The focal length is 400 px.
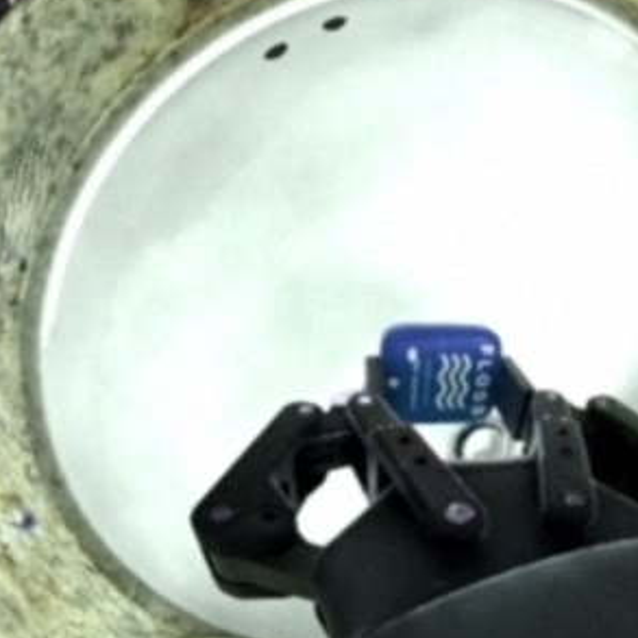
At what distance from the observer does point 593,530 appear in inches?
2.38

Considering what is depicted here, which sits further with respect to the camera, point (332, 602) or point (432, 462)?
point (432, 462)

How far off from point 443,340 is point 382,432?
0.066m

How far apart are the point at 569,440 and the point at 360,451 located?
0.064 meters

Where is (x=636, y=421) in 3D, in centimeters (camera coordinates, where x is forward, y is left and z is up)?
(9.2, -9.9, -3.0)

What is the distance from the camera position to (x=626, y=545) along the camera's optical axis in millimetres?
32

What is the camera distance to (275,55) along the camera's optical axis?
15.5 centimetres

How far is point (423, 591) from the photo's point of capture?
0.183ft

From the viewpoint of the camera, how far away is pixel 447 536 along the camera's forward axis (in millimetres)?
63

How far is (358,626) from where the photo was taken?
0.165 ft

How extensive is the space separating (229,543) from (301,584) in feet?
0.057

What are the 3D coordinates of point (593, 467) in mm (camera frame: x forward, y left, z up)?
(106, -94, -50)

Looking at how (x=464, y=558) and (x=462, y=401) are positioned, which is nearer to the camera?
(x=464, y=558)

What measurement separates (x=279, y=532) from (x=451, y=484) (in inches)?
1.48

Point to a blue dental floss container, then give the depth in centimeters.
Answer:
[454, 382], 15.4 centimeters

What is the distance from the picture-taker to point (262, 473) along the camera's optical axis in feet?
0.293

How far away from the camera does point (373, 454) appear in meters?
0.098

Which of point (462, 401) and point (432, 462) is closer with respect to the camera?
point (432, 462)
